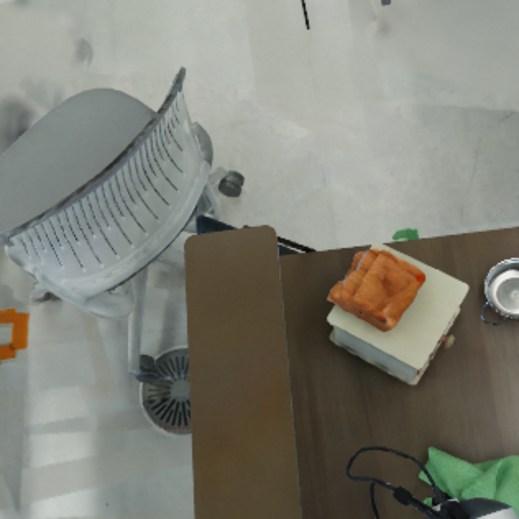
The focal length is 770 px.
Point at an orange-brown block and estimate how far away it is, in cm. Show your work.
Position in the image: (380, 275)
Opposite edges: (358, 318), (395, 254)
Size in the image = √((395 - 358)² + (318 - 254)²) = 74 px
True size ≈ 10.5 cm
Depth = focal length · true size / size in the image = 770 · 10.5 / 74 = 109.3 cm
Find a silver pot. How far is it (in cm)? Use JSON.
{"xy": [509, 281], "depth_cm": 119.8}
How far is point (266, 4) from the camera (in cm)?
238.2
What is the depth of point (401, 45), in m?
2.214
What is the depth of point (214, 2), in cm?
243.4
